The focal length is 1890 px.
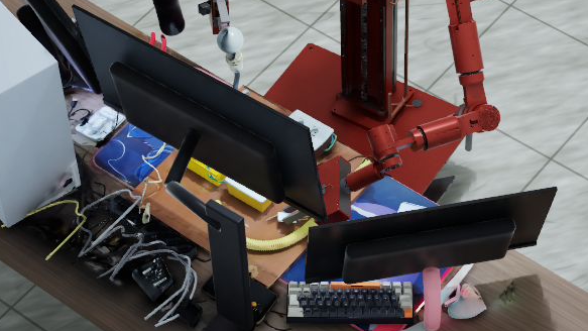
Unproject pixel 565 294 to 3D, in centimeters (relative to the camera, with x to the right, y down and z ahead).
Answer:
(62.1, 29.4, 431.8)

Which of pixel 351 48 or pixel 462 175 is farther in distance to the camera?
pixel 462 175

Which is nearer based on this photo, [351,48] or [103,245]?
[103,245]

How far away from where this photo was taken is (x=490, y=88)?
573.1 cm

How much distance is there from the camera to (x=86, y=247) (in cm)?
445.0

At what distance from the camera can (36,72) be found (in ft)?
13.76

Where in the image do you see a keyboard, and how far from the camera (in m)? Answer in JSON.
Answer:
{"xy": [319, 309], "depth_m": 4.269}

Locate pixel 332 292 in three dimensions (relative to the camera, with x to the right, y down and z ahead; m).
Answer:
(0.087, 0.288, 4.299)

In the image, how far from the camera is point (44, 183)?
4.46m

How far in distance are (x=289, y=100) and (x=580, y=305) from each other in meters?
1.35

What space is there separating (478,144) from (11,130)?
70.08 inches

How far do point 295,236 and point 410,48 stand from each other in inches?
62.11

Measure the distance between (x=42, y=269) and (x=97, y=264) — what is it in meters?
0.13

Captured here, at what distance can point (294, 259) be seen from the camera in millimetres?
4386

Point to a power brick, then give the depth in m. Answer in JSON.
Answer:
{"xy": [150, 278], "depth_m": 4.359}

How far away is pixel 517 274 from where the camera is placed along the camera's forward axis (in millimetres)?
4357

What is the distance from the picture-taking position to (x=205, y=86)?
4064 mm

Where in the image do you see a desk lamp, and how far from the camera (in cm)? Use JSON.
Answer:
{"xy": [233, 45], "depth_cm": 436.3}

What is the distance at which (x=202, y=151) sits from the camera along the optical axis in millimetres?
4253

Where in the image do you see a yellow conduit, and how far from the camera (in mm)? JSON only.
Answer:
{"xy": [267, 244], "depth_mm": 4389}
